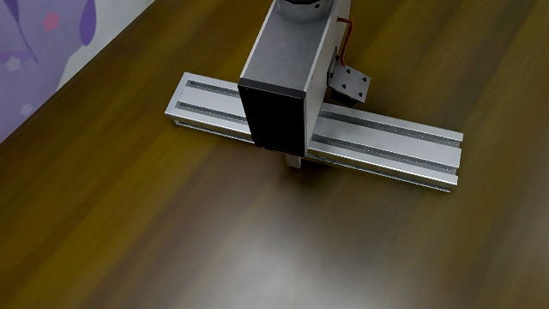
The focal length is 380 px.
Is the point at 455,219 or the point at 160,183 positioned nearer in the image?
the point at 455,219

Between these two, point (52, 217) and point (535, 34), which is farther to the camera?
point (535, 34)

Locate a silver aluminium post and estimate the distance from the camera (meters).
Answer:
(414,159), 0.386 meters

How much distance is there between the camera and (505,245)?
0.37m

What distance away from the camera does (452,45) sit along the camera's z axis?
0.47 m

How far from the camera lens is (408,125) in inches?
15.56

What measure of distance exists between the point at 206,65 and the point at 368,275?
0.31m

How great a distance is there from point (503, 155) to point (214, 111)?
1.028 ft

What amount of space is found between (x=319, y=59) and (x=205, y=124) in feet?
0.65

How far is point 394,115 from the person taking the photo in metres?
0.43

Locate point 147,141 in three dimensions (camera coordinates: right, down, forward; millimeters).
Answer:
(-148, -15, 446)

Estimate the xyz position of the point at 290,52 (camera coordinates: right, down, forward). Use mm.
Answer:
(10, -66, 248)

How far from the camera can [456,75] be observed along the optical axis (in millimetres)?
452

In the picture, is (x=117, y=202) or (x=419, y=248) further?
(x=117, y=202)

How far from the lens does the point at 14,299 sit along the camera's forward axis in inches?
14.95

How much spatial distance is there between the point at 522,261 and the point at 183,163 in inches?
13.90

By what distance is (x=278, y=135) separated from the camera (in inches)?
11.19

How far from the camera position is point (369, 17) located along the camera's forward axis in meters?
0.50
